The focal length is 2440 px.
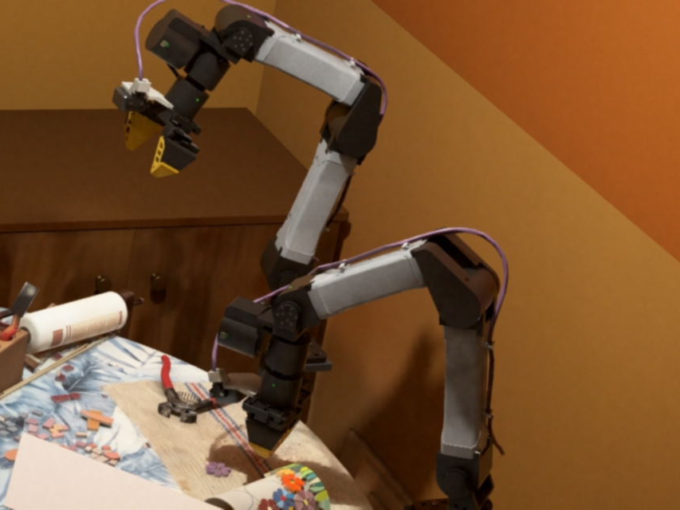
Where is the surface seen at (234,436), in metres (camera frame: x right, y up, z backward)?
(-0.157, -0.270, -3.630)

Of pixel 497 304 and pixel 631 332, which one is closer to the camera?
pixel 497 304

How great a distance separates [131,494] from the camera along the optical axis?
9.848 ft

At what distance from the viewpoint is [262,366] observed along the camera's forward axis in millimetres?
3963

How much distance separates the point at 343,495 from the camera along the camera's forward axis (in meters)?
3.533

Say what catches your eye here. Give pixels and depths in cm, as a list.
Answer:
- white bottle [100, 308]: 380.3 cm

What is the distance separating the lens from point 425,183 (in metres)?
4.459

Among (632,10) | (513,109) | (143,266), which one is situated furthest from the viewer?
(143,266)

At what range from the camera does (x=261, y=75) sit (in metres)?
5.047

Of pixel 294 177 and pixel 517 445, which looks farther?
pixel 294 177

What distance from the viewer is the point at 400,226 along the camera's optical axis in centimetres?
454.8

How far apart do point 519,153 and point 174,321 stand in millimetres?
821

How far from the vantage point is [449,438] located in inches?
132.60

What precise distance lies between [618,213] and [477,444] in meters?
0.686

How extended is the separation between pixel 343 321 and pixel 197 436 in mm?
1187

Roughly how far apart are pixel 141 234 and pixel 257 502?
1295 mm

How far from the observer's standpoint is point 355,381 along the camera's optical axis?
15.524ft

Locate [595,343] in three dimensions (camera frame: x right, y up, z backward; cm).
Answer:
(41.7, -14.5, -397.9)
